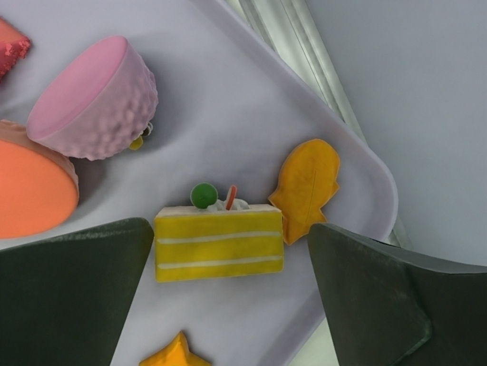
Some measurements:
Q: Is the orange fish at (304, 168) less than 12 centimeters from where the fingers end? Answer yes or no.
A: Yes
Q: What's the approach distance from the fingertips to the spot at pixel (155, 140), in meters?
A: 0.037 meters
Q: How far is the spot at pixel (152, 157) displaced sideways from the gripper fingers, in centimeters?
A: Left: 4.4 centimeters
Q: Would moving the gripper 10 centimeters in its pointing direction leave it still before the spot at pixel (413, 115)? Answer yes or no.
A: No
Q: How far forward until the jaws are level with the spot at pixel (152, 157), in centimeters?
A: 3.1 centimeters
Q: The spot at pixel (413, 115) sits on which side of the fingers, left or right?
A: Right
